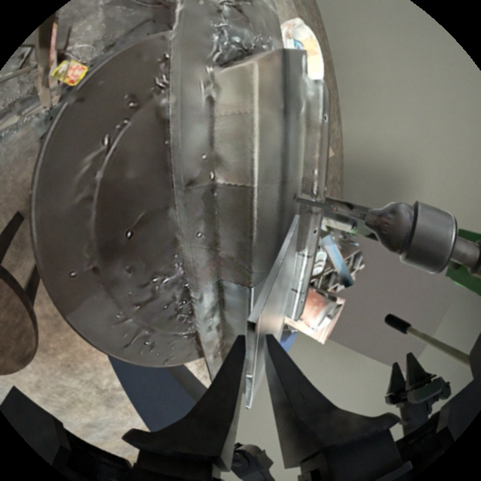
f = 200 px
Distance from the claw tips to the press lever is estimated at 0.297 m.
